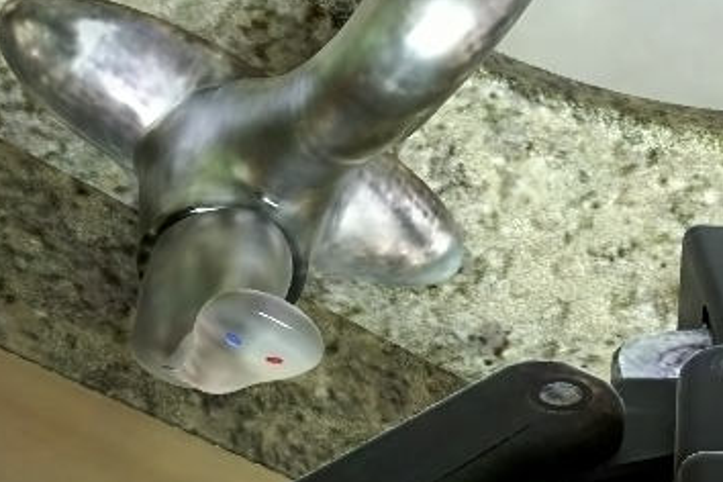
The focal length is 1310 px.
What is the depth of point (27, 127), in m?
0.414
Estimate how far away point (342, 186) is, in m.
0.364
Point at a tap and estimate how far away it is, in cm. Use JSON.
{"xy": [354, 190], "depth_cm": 41.3}
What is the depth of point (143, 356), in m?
0.335
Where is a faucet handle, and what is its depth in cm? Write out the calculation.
Pixel: (178, 335)
Edges: (130, 333), (292, 279)
Span in the image = √((292 − 130)² + (333 − 279)²) = 171 px
Actual span ≈ 4.6 cm
Distance = focal length × actual span / span in the image = 1310 × 4.6 / 171 = 35.2 cm
